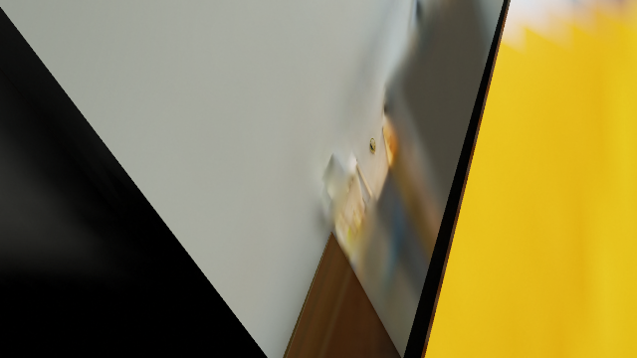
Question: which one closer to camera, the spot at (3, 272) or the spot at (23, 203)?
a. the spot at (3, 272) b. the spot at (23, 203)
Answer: b.

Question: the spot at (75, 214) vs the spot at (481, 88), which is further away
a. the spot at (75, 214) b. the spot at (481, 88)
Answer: b.

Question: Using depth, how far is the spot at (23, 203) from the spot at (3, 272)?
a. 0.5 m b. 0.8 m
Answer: a.

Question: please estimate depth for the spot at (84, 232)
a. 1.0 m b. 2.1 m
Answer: b.

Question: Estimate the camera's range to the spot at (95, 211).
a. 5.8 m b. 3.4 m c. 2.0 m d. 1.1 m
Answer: c.

